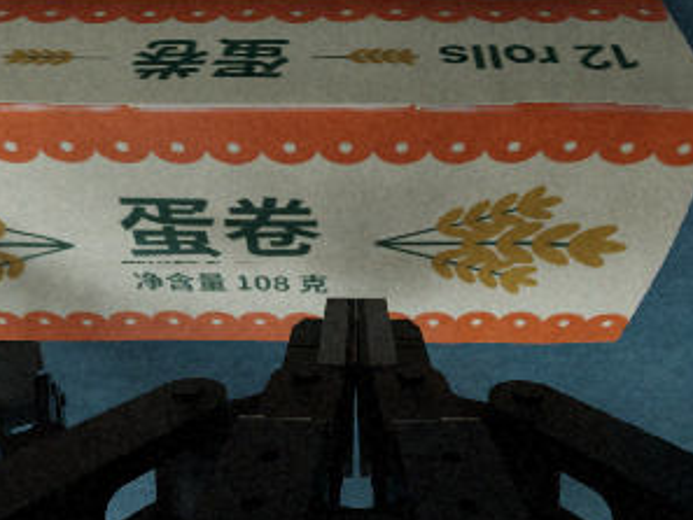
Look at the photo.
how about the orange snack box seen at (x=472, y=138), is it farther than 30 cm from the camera no
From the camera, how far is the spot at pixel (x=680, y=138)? 14.5 cm
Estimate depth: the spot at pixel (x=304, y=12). 16.4 cm
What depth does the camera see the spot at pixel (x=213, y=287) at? 18.7 cm
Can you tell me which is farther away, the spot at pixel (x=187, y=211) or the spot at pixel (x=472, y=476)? the spot at pixel (x=187, y=211)
